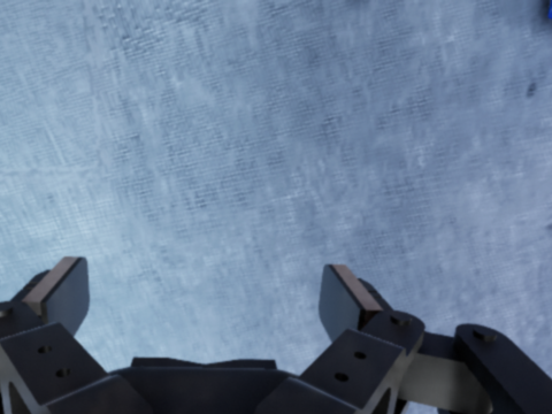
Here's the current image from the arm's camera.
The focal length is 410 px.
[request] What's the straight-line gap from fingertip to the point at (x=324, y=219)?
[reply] About 104 millimetres
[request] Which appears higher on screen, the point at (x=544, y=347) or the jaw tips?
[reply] The jaw tips
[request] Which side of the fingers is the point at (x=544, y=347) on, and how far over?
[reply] Right 211 millimetres
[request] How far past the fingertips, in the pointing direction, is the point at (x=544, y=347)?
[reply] About 76 millimetres
